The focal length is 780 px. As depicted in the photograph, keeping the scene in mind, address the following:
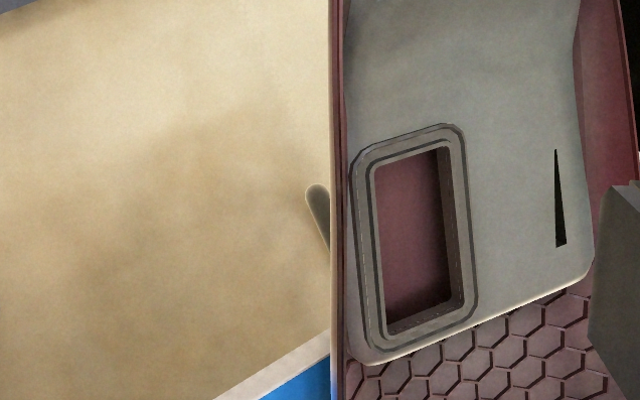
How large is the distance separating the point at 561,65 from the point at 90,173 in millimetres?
315

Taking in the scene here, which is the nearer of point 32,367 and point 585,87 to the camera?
point 585,87

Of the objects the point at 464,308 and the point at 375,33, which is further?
the point at 464,308

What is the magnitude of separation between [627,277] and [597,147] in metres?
0.142

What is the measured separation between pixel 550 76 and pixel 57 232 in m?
0.332

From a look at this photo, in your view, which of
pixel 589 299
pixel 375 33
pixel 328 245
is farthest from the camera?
pixel 328 245

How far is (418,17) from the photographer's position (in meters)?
0.157

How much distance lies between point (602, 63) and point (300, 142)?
11.95 inches

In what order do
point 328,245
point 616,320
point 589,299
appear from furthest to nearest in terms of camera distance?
point 328,245 > point 589,299 > point 616,320

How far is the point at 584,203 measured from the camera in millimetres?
208

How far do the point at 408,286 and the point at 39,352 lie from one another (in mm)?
327

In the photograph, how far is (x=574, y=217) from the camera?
8.16 inches

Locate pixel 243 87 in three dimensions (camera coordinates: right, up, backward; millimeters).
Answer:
(-45, 66, -457)

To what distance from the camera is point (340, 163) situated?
0.524ft

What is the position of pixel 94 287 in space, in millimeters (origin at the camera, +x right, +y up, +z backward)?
(-135, -52, -463)

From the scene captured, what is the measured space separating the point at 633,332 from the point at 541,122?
0.436 feet

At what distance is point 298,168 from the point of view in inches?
19.16

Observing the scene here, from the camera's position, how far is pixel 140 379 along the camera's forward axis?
0.494 metres

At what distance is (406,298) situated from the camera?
0.680 ft

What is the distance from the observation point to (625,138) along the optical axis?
0.639ft

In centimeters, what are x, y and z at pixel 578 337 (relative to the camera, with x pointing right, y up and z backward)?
(7.8, -4.1, -23.4)

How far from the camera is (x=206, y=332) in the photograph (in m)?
0.501

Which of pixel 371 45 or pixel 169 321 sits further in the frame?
pixel 169 321
